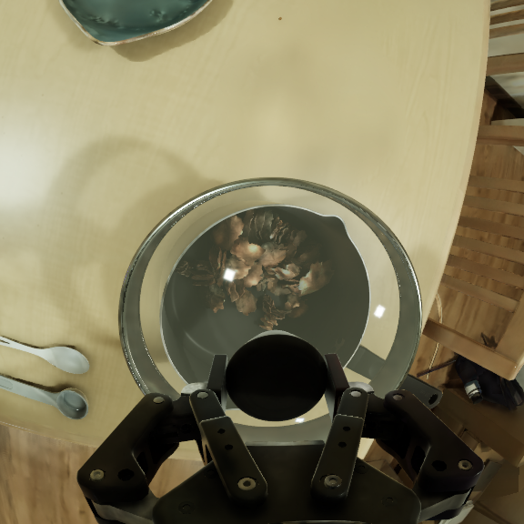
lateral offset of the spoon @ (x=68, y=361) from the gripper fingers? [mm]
left: 230
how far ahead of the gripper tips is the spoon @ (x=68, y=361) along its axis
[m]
0.142
